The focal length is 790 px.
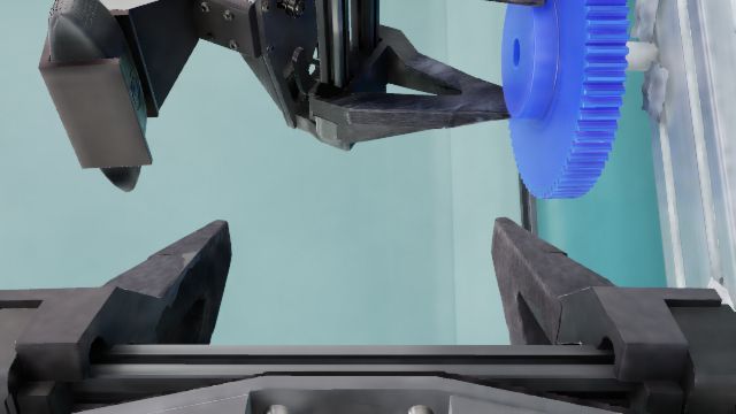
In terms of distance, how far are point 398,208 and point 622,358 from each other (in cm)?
53.3

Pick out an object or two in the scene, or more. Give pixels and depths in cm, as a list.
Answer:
- large blue gear (575, 73): 28.8 cm

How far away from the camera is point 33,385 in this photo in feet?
0.45

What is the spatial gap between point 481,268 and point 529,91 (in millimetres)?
338

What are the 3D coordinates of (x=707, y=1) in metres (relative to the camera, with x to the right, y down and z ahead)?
(0.124, -0.075, 0.290)

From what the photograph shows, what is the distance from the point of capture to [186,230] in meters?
0.66

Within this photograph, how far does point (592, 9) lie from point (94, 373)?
207 millimetres

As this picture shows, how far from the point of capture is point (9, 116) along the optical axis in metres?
0.69

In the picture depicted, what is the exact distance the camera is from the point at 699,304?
148 mm

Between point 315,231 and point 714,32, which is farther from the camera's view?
point 315,231

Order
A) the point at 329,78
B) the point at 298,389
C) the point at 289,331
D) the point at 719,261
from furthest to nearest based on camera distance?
the point at 289,331 → the point at 329,78 → the point at 719,261 → the point at 298,389

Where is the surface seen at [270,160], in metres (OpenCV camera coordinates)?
(-0.084, -0.040, 0.684)

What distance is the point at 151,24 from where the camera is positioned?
0.32 meters

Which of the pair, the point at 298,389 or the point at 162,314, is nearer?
the point at 298,389

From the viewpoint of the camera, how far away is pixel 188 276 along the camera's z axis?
18.9 centimetres

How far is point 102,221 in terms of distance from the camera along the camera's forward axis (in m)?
0.66

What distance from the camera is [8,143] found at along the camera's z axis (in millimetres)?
685

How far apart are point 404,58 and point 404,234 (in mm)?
297
